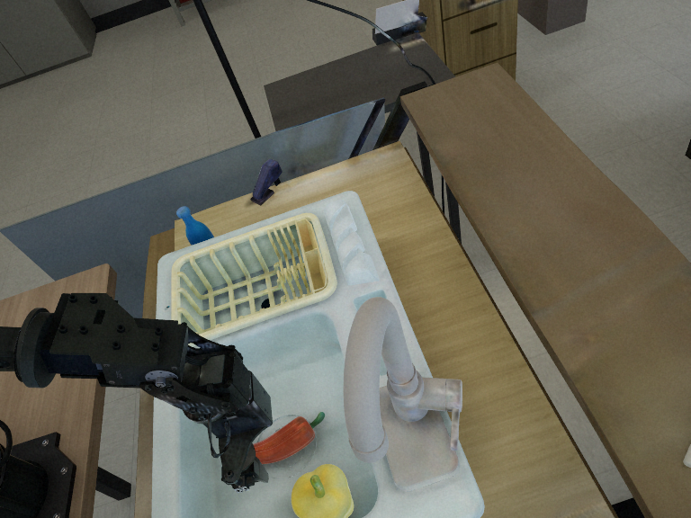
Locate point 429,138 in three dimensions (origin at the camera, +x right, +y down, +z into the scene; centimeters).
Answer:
(11.0, -15.7, 64.6)

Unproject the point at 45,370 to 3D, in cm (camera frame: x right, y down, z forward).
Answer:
(-18.8, 7.0, 31.0)

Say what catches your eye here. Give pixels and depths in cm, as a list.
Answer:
- red chili pepper (298, 435): 46.0 cm
- gray faucet spout (363, 350): 25.5 cm
- yellow bell pepper (325, 491): 40.1 cm
- blue bottle (192, 228): 63.6 cm
- yellow dish rack (314, 265): 57.0 cm

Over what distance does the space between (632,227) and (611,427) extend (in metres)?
0.210

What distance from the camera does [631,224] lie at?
0.489 metres

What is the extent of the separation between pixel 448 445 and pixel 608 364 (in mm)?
150

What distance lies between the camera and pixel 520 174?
1.860 ft

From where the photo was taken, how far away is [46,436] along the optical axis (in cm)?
60.3

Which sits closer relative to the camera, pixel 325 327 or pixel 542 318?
pixel 542 318

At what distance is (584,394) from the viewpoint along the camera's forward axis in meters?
0.396

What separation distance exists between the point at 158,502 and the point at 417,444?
224 millimetres

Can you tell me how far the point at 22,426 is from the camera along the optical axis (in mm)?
630

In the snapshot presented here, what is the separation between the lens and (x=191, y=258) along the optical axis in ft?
1.931

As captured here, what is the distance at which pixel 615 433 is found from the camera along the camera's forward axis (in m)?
0.373

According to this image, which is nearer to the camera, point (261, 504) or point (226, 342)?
point (261, 504)

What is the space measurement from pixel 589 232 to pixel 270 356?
0.356 m

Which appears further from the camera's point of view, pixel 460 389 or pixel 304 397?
pixel 304 397

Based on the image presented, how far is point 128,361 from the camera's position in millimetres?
302
